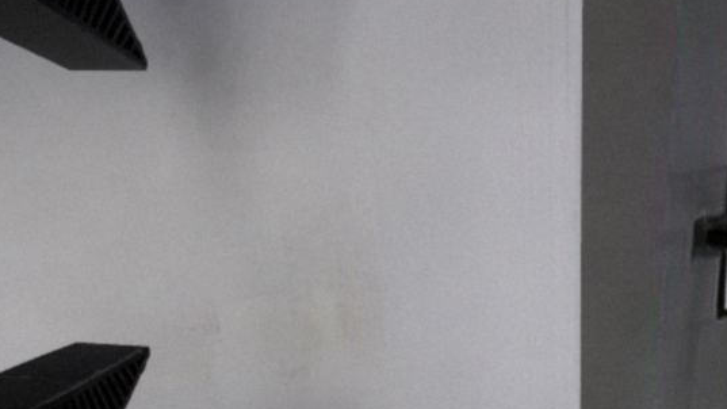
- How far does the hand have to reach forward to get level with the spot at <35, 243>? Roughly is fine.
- approximately 8 cm
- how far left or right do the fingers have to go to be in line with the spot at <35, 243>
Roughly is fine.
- 10 cm left
